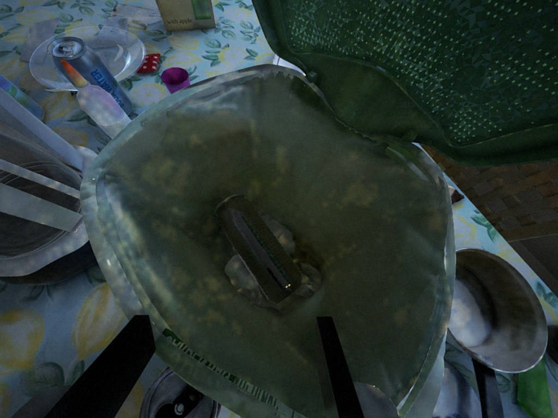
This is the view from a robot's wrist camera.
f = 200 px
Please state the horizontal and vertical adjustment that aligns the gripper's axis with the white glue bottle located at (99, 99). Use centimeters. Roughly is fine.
Left: 27cm / up: 16cm
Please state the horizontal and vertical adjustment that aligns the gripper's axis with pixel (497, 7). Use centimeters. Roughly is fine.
Right: 13cm / up: 15cm
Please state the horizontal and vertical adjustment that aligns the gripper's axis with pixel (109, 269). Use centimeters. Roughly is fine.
Left: 9cm / up: 1cm
